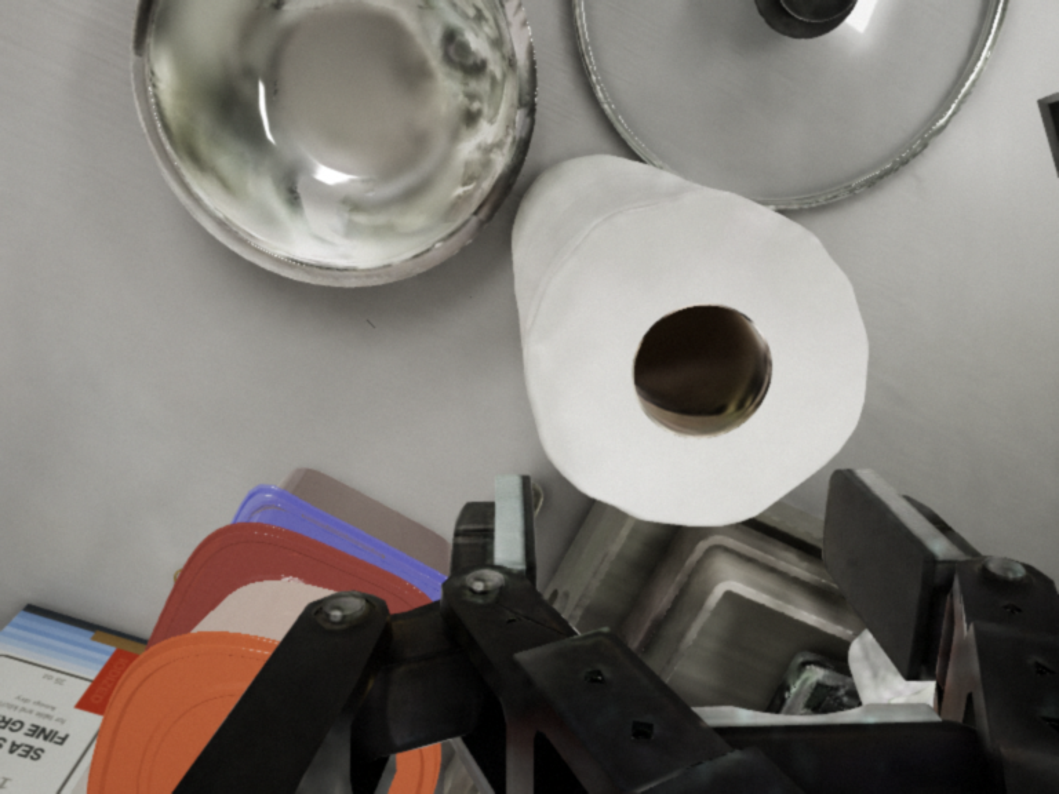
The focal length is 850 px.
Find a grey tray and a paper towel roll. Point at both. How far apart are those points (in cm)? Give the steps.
Grey tray: pixel (703, 536), depth ≈ 49.3 cm
Paper towel roll: pixel (748, 345), depth ≈ 27.8 cm
Gap across the image ≈ 10.3 cm
Depth gap = 49.3 - 27.8 = 21.5 cm
Total distance = sqrt(gap across the image^2 + depth gap^2) = sqrt(10.3^2 + 21.5^2) = 23.8 cm
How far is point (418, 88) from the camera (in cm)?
48.8
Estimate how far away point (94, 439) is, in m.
0.55
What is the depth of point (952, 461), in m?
0.57
